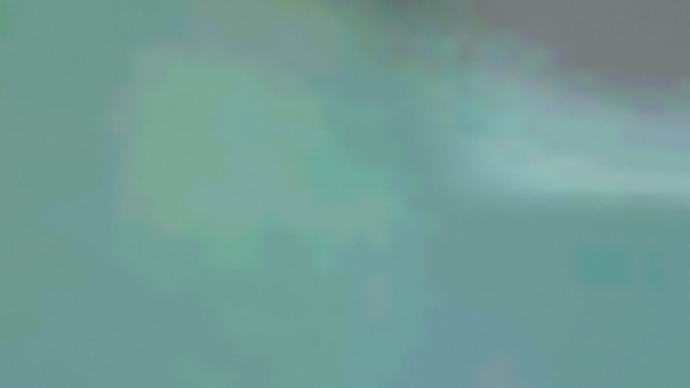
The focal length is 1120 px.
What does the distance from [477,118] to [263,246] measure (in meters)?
0.018

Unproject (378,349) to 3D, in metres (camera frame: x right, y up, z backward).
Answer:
(0.002, -0.010, -0.075)

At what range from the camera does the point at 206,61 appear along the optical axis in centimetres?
8.0

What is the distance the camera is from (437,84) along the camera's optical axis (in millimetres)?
82

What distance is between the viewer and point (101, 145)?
0.254 ft

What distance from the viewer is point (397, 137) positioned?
80 millimetres

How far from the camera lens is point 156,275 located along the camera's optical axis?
0.075 metres

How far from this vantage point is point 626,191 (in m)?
0.080

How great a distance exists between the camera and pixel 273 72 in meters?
0.081

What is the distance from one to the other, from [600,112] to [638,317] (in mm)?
16

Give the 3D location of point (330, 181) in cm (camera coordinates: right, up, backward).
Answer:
(-0.1, 0.1, -7.8)

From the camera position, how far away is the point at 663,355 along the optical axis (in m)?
0.076

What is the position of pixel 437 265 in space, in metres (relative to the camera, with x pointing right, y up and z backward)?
(0.006, -0.005, -0.077)

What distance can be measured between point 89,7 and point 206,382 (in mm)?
28

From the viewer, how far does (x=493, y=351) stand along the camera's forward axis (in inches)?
2.97
